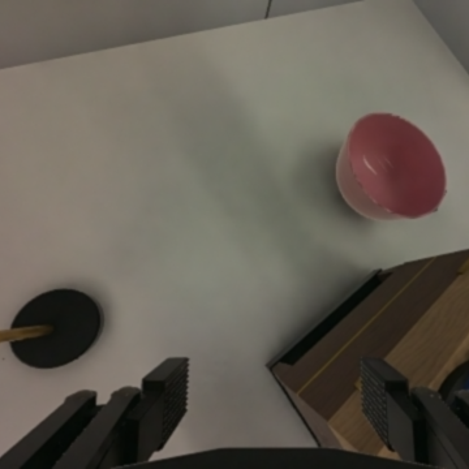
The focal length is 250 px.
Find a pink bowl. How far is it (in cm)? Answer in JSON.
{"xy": [382, 186], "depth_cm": 38.9}
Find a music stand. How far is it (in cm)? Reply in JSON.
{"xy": [57, 313], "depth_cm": 23.4}
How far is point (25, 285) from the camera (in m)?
0.25
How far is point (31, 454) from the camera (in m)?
0.04
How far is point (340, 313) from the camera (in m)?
0.31
